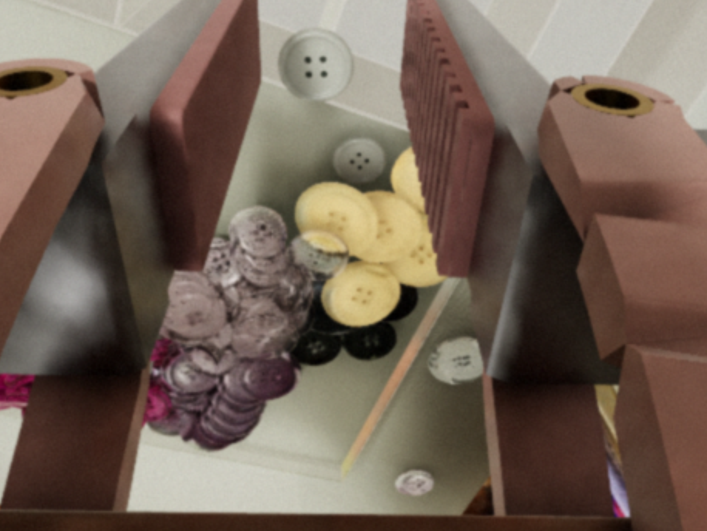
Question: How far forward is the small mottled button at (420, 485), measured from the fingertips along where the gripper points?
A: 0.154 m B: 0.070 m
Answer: B

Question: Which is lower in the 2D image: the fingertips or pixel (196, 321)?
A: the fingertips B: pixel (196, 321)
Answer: B

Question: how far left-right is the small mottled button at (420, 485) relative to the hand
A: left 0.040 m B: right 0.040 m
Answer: B

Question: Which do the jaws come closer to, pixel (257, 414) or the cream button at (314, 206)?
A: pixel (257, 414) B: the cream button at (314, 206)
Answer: B

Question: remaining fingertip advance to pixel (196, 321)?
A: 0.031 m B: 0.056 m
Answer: B

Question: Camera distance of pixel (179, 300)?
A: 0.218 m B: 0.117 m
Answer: A

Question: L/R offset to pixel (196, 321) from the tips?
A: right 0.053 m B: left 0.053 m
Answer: B

